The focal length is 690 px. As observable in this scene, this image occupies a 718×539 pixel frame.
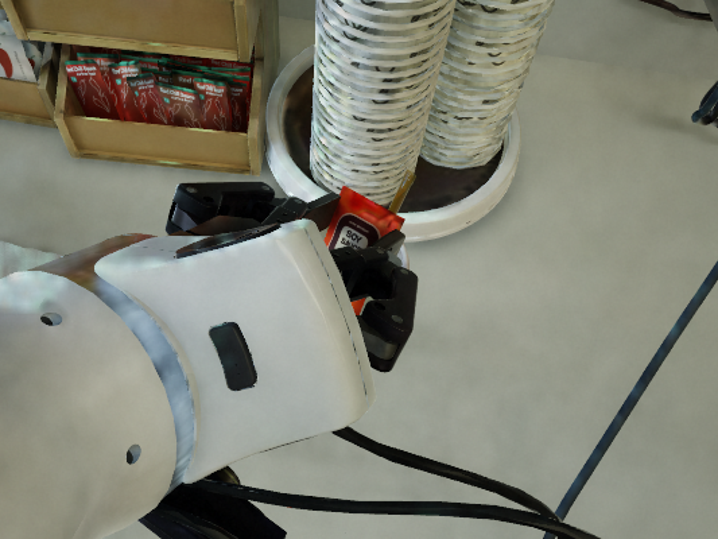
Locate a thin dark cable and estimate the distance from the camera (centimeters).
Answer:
(577, 489), 39.3 centimeters

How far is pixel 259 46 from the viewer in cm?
55.5

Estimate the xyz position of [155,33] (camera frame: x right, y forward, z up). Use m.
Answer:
(-0.142, 0.476, 0.165)

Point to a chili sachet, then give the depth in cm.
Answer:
(190,115), 56.4 cm

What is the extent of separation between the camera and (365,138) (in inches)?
19.59

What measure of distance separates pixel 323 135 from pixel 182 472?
1.151ft

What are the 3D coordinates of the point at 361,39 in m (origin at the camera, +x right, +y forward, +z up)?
(0.002, 0.424, 0.142)

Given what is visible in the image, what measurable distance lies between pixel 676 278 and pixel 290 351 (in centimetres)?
48.0

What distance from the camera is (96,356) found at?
0.186m

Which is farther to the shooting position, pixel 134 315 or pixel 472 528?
pixel 472 528

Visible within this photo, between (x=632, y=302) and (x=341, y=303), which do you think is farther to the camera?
(x=632, y=302)

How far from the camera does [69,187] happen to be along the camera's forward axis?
58.4 cm

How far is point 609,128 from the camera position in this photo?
66.4 cm

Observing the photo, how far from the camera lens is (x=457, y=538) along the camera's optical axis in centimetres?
46.6

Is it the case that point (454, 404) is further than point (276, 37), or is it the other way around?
point (276, 37)

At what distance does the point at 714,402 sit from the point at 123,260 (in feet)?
1.582

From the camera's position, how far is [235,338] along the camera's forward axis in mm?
201

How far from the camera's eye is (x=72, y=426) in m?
0.173

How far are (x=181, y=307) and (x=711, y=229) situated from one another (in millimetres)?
550
